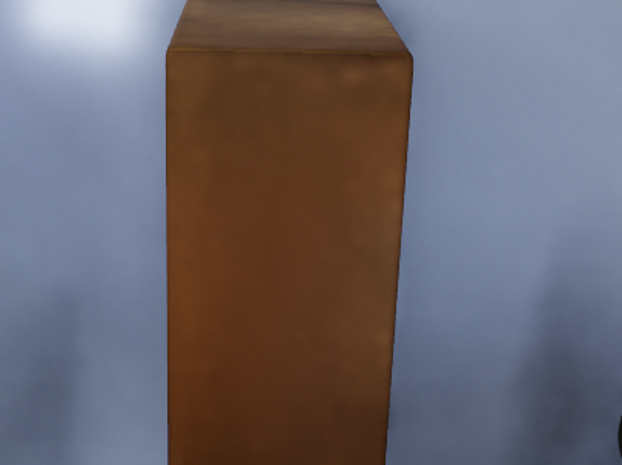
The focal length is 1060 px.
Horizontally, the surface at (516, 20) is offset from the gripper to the right.
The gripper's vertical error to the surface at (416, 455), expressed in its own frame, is 7.2 centimeters down.
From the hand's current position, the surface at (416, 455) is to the right.
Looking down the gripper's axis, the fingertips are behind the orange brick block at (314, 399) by 2.4 centimeters.
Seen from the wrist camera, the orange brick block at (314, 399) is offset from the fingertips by 0.7 centimeters to the right.
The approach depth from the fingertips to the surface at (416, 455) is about 6.9 centimeters.
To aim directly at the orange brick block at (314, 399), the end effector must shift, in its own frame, down.
